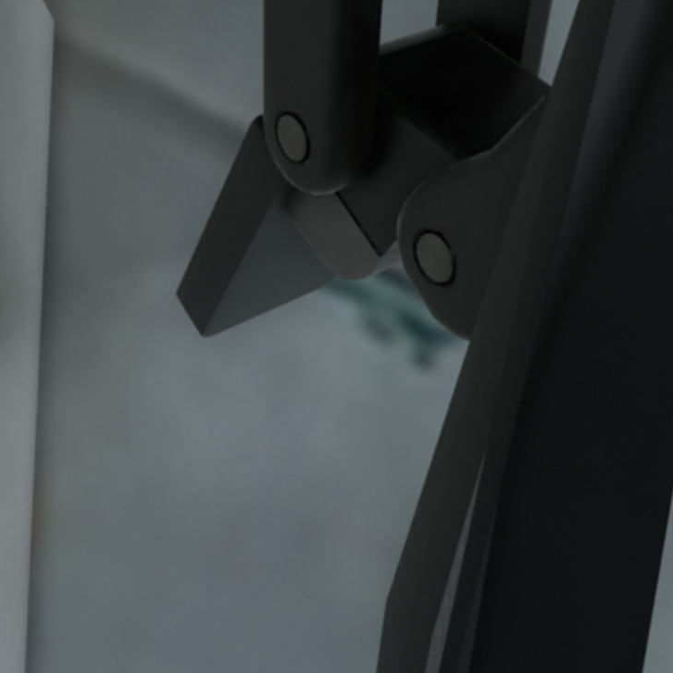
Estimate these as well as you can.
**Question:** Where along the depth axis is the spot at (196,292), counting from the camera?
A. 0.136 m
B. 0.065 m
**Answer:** A

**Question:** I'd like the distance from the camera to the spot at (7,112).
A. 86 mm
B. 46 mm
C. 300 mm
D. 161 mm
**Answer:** D

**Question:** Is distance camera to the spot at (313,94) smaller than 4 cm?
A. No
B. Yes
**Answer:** A

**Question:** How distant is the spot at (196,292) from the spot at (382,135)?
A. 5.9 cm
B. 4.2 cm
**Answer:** B

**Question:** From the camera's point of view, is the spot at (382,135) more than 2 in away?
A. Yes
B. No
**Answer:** A

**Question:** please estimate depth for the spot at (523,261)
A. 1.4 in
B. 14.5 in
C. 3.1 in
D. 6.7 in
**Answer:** A

